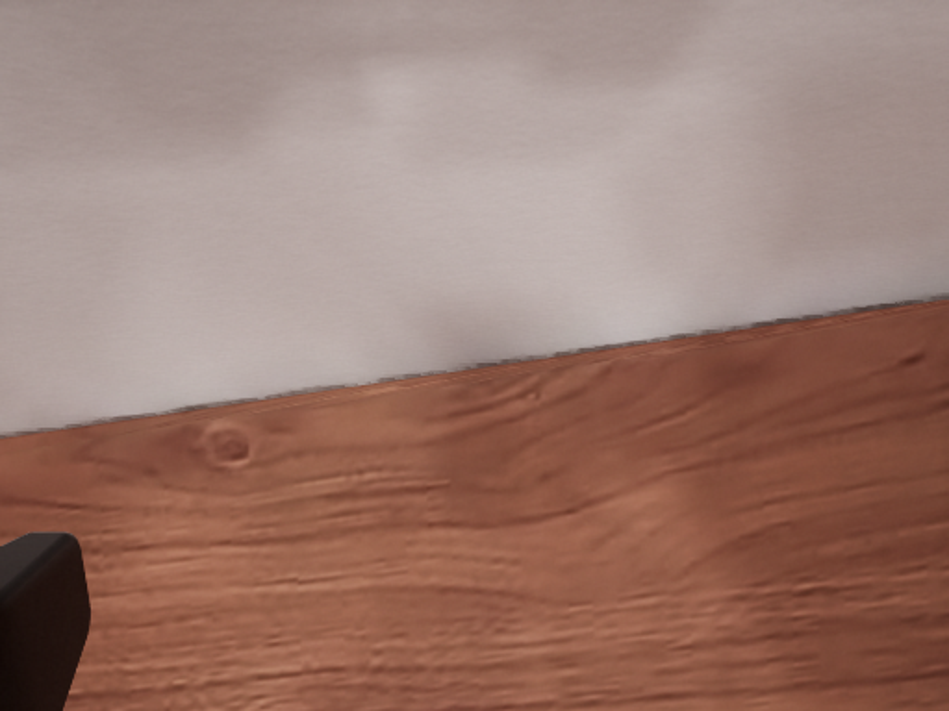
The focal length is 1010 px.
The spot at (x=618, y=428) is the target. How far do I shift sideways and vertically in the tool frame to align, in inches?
The sideways and vertical offset from the gripper's axis to the spot at (x=618, y=428) is 1.7 inches right and 3.8 inches down.
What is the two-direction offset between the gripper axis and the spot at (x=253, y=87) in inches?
Move the gripper 1.9 inches left and 1.3 inches up.
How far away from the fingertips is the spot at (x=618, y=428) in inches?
10.1 inches away.
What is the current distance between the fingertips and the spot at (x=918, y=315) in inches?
About 11.5 inches.
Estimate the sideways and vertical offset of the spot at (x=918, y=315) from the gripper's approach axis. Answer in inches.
The in-plane displacement from the gripper axis to the spot at (x=918, y=315) amounts to 5.7 inches right and 2.3 inches down.
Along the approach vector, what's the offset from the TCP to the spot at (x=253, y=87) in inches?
4.6 inches more.
